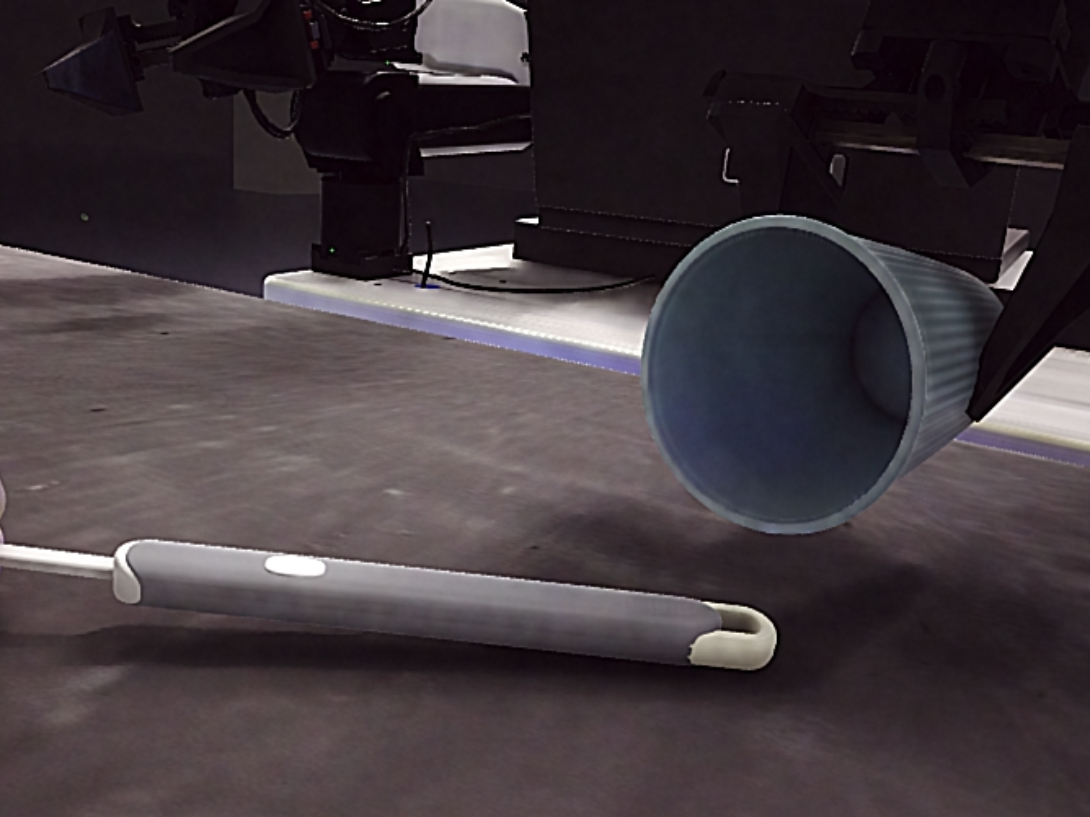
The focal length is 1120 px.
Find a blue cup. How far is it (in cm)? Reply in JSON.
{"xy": [816, 424], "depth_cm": 36.6}
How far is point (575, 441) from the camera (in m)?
0.468
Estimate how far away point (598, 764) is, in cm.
23.5
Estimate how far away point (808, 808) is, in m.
0.225
